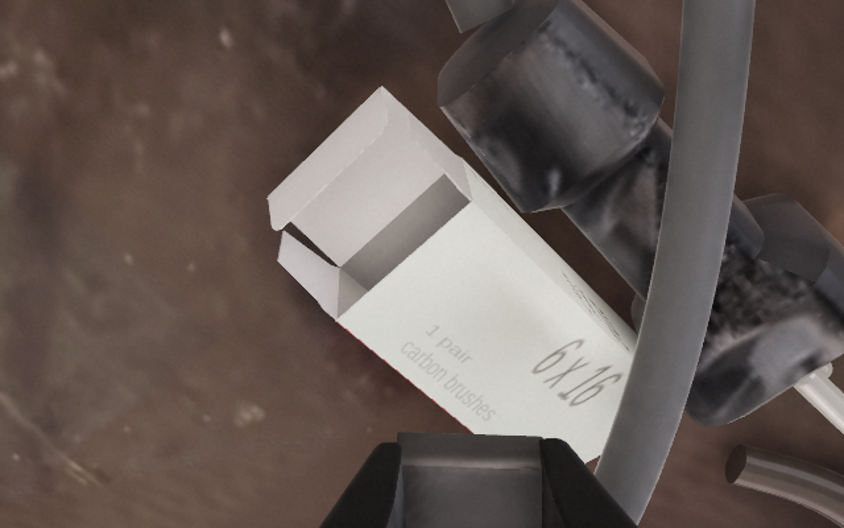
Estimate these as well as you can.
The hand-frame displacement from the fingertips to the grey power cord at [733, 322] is 0.04 m right, 0.00 m up and 0.03 m forward.
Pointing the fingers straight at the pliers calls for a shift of 0.07 m right and 0.05 m down.
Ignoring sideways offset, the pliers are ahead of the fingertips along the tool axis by 0.05 m.
